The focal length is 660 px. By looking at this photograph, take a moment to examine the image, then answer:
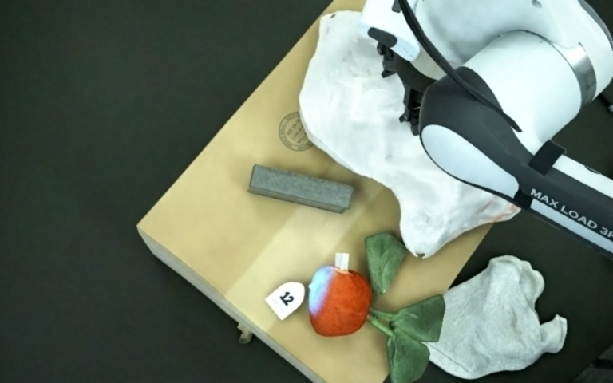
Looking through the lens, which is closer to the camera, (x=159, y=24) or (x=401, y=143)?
(x=401, y=143)

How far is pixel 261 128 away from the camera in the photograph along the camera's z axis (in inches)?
34.00

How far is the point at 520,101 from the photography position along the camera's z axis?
1.698 feet

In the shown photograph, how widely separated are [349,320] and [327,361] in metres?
0.079

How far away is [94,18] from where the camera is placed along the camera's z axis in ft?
3.701

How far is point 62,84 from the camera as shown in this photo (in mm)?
1098

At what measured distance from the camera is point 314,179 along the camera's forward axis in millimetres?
807

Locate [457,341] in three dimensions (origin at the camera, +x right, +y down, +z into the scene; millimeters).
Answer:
(249, 248, 1093)

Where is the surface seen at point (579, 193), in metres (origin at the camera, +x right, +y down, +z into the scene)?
(0.200, 0.001, 0.485)

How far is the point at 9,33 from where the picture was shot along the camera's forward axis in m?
1.102

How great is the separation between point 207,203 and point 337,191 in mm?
164

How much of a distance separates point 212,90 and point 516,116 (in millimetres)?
708

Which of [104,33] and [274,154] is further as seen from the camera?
[104,33]

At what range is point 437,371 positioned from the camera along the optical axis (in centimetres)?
109.5

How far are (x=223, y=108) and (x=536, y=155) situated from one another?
2.342 feet

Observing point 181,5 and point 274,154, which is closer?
point 274,154

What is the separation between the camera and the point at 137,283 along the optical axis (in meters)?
1.054
